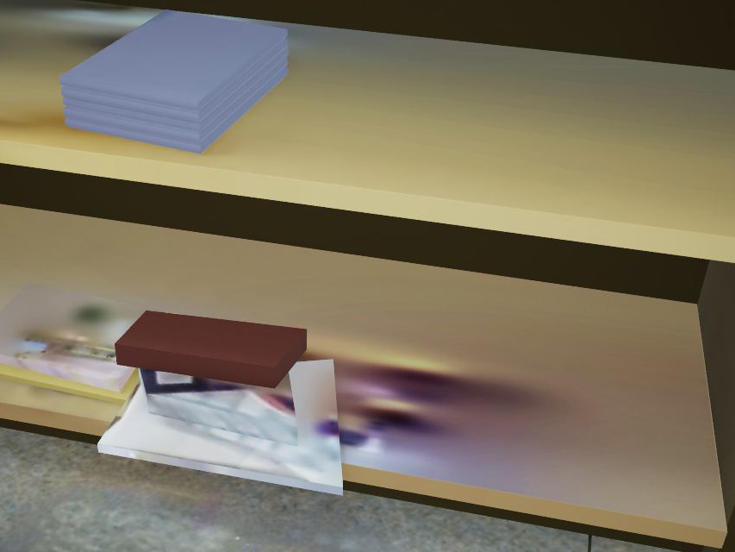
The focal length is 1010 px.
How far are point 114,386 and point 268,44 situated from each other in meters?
0.396

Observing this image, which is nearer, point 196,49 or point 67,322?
point 196,49

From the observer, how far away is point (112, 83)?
0.887m

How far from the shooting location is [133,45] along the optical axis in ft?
3.161

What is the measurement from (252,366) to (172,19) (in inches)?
14.40

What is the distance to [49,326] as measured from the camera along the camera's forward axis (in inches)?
44.96

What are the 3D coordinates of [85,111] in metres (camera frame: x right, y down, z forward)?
(-0.256, -0.149, 0.907)

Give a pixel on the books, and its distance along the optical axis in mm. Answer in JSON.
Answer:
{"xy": [28, 322], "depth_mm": 1147}

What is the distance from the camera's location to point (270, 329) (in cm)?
108.1

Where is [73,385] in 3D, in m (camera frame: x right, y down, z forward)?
(-0.317, 0.118, 1.078)

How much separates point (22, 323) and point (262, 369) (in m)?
0.311

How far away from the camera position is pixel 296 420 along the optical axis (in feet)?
3.421

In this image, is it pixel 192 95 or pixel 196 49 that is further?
pixel 196 49

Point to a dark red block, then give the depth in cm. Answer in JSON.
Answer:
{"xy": [164, 341], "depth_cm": 105.6}

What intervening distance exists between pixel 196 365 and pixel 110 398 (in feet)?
0.341

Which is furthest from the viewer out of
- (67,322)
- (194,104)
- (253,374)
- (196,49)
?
(67,322)

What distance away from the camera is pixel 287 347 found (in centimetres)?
105.7

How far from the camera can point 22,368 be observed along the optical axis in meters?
1.096

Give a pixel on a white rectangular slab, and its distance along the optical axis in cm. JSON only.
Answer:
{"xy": [224, 454], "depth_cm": 99.6}

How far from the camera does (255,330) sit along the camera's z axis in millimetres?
1079
